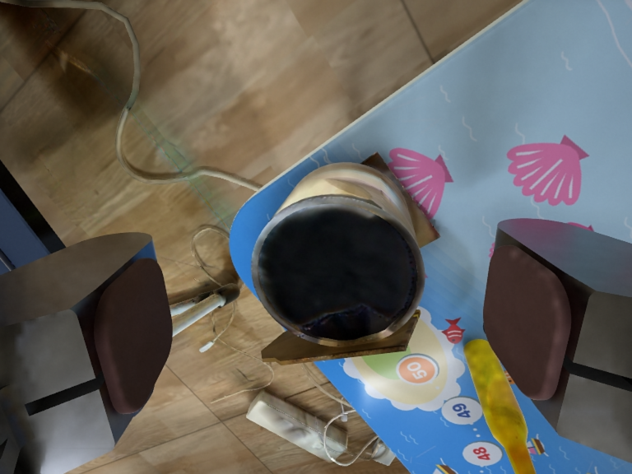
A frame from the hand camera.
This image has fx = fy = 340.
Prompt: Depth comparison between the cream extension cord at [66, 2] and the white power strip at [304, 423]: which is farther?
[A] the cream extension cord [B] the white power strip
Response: [B]

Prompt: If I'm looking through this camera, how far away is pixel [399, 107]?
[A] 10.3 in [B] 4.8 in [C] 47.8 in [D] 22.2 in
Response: [B]

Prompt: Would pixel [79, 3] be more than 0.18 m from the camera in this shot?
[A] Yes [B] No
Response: [A]

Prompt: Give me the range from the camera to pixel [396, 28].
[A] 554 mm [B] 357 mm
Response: [B]

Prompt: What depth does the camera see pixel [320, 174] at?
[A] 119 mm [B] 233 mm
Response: [A]

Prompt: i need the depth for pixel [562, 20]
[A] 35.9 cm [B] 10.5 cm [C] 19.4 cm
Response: [B]

